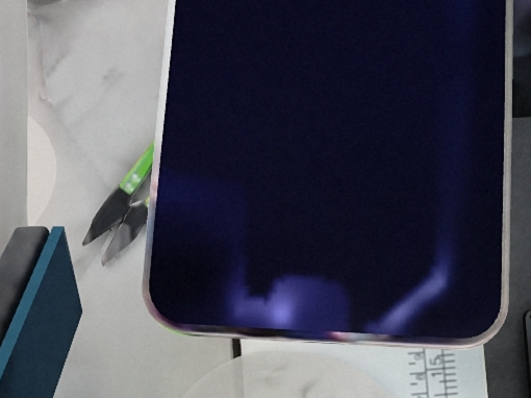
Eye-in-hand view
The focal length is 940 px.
<question>how far ahead of the gripper tips is the green thread snips along its axis
I need it in millimeters.</question>
<answer>229 mm</answer>
<question>In order to align with the green thread snips, should the arm translate left or right?</question>
<answer>left</answer>
<question>my fingertips and the black phone: how far apart in millimeters?</question>
<answer>33 mm</answer>
<question>Where does the spot at (x=71, y=193) sit, left or right, with respect to the gripper?</question>
<answer>left</answer>
<question>Which way is the spot at (x=384, y=106) from the fingertips, left or right, and how far in millimeters?</question>
<answer>right by 12 mm</answer>
<question>Determine whether the spot at (x=289, y=184) is within 60 mm of the end-effector fingertips.</question>
<answer>yes</answer>
